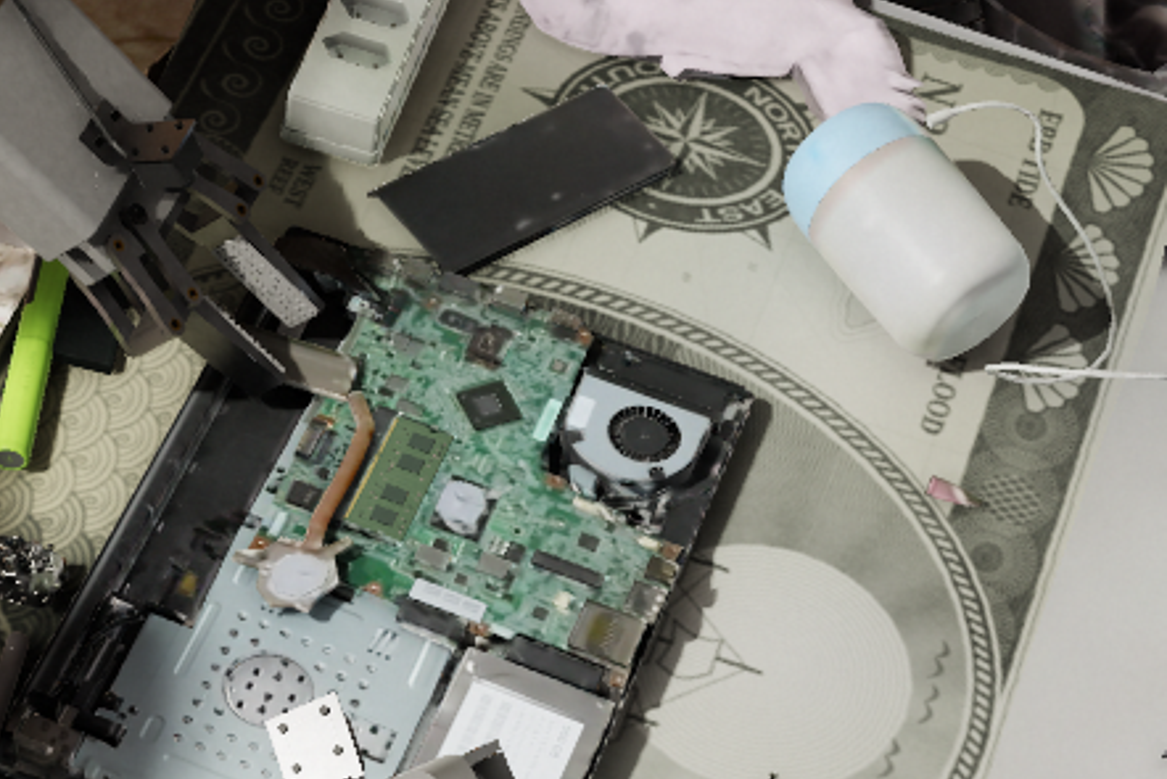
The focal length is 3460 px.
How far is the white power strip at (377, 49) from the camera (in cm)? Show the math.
Actual size ≈ 5.9 cm
Endpoints: (319, 24), (419, 68)
Size in the image = √((419 - 319)² + (68 - 24)²) = 109 px
Distance = focal length × actual size / size in the image = 3460 × 5.9 / 109 = 187.3 cm
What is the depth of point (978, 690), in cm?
157.8
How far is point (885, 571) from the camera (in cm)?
161.3
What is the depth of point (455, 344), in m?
1.644
